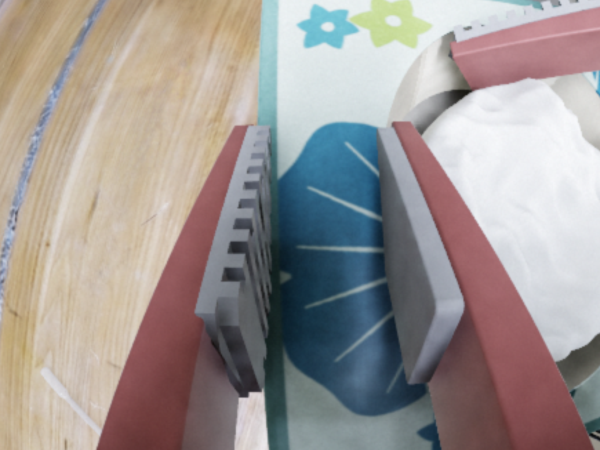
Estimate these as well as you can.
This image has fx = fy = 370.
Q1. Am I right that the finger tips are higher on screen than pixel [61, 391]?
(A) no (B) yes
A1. B

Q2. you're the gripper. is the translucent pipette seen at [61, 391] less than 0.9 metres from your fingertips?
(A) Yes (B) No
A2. A

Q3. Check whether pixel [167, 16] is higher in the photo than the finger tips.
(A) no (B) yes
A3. B

